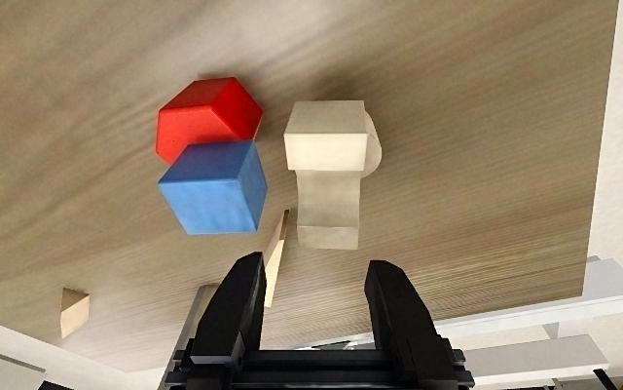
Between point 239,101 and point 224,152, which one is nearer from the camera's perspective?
point 224,152

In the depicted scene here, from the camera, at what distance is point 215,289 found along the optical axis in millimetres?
261

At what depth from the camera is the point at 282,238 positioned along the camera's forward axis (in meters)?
0.174

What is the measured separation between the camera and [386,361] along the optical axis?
0.090 meters

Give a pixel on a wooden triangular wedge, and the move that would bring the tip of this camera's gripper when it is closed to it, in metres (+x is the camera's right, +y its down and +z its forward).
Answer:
(271,261), offset (-0.031, 0.012, 0.063)

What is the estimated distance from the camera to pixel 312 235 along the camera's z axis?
0.408ft

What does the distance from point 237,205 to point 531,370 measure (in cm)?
53.4

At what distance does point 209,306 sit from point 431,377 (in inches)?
2.87

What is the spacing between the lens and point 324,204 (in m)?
0.125

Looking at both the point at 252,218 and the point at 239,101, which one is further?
the point at 239,101

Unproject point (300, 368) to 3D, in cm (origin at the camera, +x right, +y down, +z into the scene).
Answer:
(-0.4, 5.8, 9.1)

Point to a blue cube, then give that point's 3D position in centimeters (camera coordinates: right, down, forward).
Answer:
[232, 186], at (-2.8, -0.3, 9.5)

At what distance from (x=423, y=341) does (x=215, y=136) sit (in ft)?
0.359

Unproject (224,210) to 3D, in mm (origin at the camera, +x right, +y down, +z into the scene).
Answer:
(-33, 6, 103)

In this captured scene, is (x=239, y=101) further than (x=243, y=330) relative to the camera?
Yes

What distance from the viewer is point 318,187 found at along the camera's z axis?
123mm

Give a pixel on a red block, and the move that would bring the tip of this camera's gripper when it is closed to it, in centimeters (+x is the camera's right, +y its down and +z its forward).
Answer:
[208,116], offset (-4.4, -6.7, -1.7)

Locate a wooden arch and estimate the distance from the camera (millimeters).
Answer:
[325,159], 97 millimeters

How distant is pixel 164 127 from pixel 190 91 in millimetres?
23

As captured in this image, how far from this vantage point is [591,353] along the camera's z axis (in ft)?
1.267

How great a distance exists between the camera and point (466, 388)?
85 millimetres
